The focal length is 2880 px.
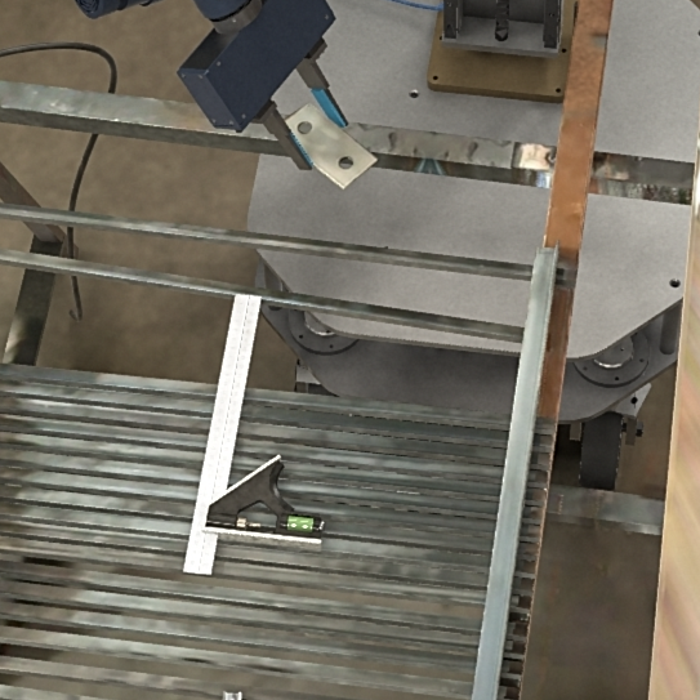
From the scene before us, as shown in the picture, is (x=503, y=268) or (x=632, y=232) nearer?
(x=503, y=268)

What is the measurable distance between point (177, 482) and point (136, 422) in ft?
0.244

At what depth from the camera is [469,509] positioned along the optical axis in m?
2.643

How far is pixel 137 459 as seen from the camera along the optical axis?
105.61 inches

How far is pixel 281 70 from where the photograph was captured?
9.057ft

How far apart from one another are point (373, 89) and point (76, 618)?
107.6cm

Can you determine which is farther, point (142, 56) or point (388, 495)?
point (142, 56)

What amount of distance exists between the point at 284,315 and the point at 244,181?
1.527 feet

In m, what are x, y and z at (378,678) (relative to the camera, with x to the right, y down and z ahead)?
(0.025, 0.292, 2.558)

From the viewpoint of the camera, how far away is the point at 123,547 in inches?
103.78

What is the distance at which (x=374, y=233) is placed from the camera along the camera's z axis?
3.365 metres

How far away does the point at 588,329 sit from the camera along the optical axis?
328.7 cm

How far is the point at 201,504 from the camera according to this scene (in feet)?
8.671

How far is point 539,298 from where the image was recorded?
275.6 centimetres

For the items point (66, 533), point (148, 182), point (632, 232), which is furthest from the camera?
point (148, 182)

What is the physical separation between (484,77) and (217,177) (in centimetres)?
56.9

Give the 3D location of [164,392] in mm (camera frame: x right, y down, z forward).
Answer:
(-176, 40, 2719)

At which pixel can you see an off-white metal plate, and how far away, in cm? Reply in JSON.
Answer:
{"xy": [334, 147], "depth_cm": 283.0}
